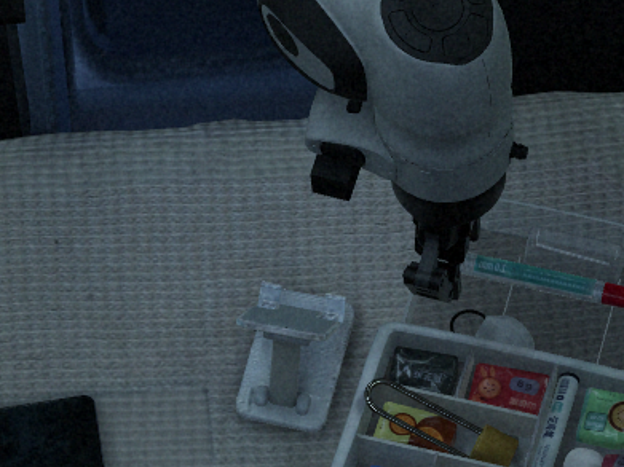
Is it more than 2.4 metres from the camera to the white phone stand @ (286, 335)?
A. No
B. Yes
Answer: B.
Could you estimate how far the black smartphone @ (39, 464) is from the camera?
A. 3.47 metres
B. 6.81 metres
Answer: A.
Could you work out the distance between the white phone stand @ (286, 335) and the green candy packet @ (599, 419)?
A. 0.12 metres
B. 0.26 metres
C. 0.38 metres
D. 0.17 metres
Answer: B.
